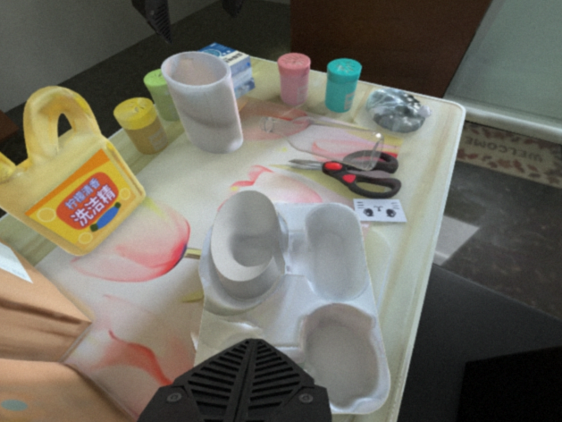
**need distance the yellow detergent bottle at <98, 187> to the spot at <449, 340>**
78.2 centimeters

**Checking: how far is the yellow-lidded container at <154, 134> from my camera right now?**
45.1 centimeters

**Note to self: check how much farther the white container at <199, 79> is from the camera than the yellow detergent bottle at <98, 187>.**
13.0 centimeters

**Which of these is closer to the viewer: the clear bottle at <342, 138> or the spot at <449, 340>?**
the clear bottle at <342, 138>

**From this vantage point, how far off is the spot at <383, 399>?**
22.3 centimeters

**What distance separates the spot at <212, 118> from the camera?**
40.9 centimeters

